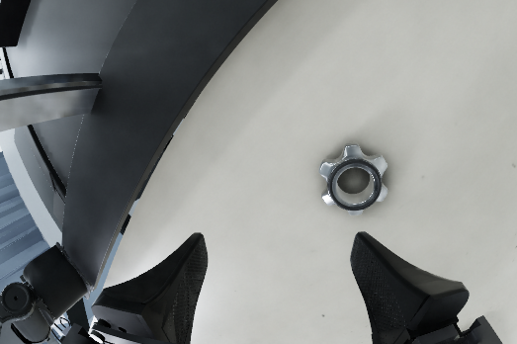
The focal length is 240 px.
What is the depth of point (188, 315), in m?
0.090
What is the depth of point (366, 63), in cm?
14.2
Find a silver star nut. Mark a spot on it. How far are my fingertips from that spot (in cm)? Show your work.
Where the fingertips would meet: pixel (280, 251), depth ≈ 12.8 cm
Silver star nut: pixel (330, 167), depth ≈ 15.8 cm
Forward = object depth - fingertip depth = 15.8 - 12.8 = 3.0 cm
Right of the fingertips ≈ 3.6 cm
Down from the fingertips ≈ -4.8 cm
Distance = √(forward² + right² + down²) = √(3.0² + 3.6² + (-4.8)²) = 6.7 cm
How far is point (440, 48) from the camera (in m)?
0.123
